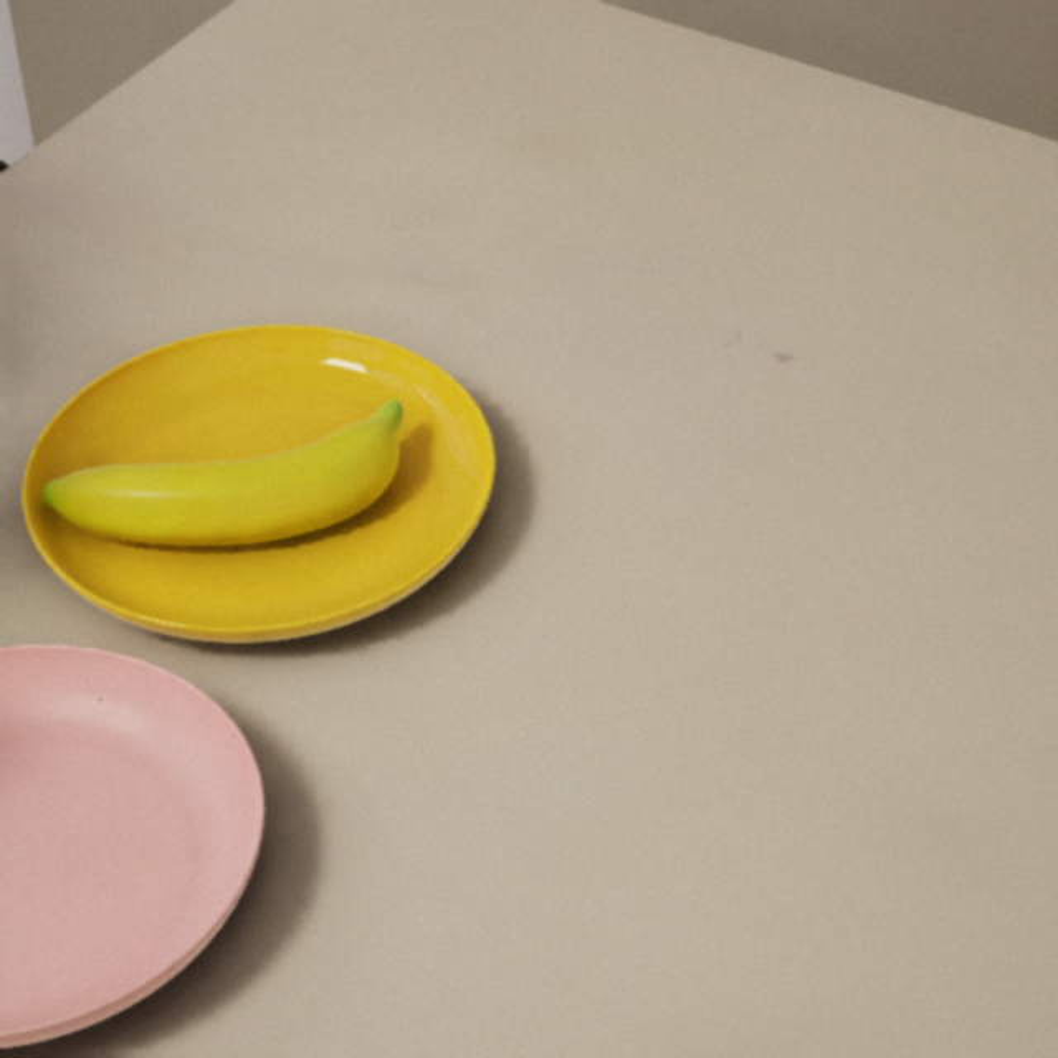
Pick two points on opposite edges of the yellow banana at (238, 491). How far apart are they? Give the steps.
True size ≈ 13.5 cm
Edge pixels: (80, 527), (398, 455)
Apparent size = √((398 − 80)² + (527 − 455)²) = 326 px
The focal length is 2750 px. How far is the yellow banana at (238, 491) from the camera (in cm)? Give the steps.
Distance = focal length × true size ÷ apparent size = 2750 × 13.5 ÷ 326 = 113.9 cm
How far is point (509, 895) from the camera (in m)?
1.01
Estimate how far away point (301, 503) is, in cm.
113.0
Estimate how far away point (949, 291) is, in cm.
127.1
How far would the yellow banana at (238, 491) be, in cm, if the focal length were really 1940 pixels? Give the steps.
Distance = focal length × true size ÷ apparent size = 1940 × 13.5 ÷ 326 = 80.3 cm
